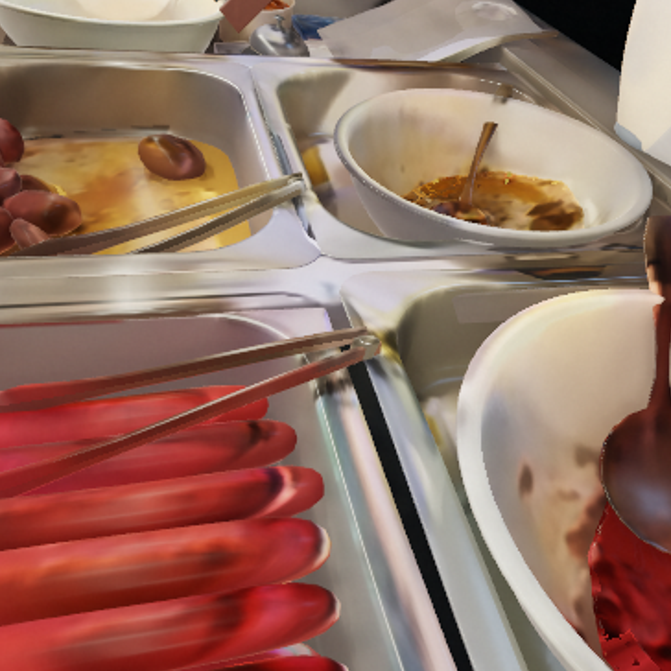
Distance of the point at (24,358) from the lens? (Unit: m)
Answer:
0.313m
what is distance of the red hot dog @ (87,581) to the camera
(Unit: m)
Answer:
0.219m
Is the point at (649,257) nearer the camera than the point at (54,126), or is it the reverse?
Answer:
the point at (649,257)
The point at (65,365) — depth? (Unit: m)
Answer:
0.321m
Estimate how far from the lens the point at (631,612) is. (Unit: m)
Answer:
0.251m
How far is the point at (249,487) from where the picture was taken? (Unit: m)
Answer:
0.259m
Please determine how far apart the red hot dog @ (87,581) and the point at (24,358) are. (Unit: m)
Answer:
0.137m
